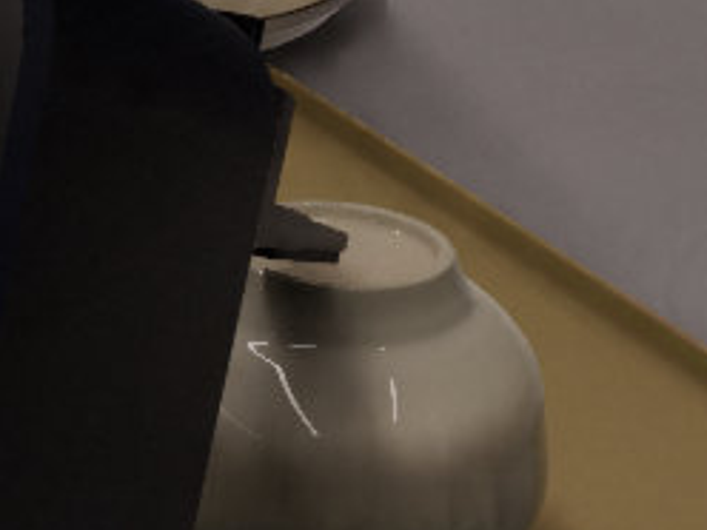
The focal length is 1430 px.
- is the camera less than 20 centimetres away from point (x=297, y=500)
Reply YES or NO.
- NO
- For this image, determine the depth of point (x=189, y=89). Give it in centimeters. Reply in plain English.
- It's roughly 19.2 centimetres from the lens.
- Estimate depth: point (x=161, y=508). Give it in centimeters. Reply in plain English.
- I'd estimate 21.6 centimetres.
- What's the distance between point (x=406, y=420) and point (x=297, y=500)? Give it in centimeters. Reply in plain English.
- Approximately 3.0 centimetres.
